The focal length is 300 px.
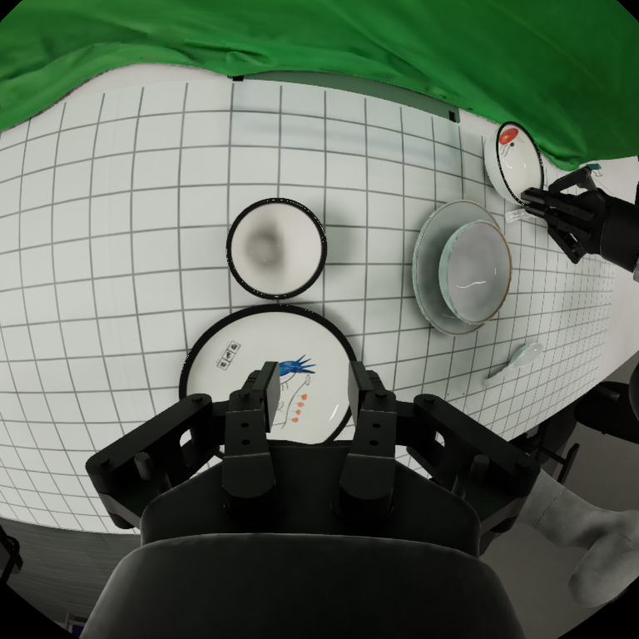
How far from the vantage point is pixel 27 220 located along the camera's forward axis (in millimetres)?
189

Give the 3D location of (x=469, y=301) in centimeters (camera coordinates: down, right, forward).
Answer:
(-2.3, 19.2, 35.2)

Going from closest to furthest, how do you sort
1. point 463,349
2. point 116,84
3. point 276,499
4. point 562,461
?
1. point 276,499
2. point 116,84
3. point 463,349
4. point 562,461

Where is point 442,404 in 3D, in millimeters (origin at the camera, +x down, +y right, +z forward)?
(32, 47, 105)

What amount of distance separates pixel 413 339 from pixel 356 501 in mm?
322

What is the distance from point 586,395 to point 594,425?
0.887 feet

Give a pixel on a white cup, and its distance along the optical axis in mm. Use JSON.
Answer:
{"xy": [284, 260], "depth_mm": 271}

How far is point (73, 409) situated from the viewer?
244 mm

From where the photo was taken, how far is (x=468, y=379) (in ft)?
1.352

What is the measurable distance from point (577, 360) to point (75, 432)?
3.226ft

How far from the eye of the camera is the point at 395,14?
0.182 meters

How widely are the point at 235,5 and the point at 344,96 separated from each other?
0.157 m

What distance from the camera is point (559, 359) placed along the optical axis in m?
0.517

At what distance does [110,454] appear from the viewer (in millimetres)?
69

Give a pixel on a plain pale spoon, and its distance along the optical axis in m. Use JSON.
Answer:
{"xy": [527, 352], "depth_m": 0.443}

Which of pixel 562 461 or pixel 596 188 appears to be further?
pixel 562 461

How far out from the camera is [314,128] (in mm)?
264

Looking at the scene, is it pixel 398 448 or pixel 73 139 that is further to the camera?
pixel 398 448

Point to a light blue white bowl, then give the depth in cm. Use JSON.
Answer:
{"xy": [470, 287], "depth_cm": 35.5}

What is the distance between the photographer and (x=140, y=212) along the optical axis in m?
0.232
